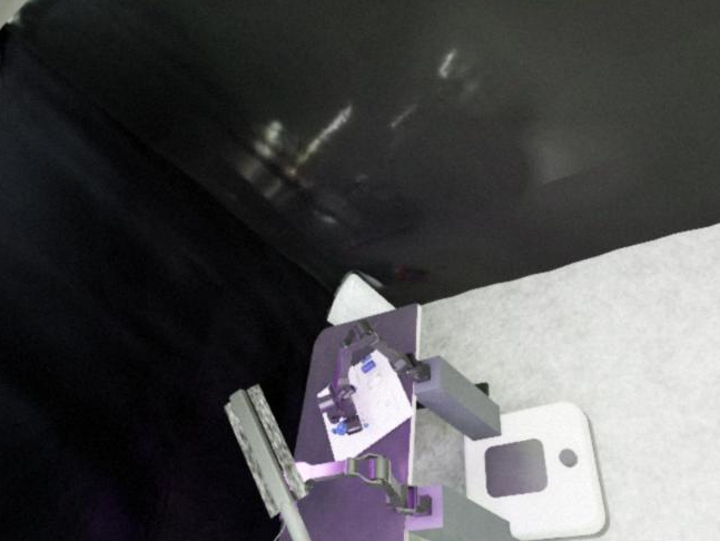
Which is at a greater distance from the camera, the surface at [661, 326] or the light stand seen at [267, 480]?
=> the surface at [661, 326]
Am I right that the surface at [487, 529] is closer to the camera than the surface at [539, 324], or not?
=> yes
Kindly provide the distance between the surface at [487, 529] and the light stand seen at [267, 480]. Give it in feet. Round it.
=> 3 feet
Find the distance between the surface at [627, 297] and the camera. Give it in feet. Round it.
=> 9 feet
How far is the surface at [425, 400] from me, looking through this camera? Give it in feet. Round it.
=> 7 feet
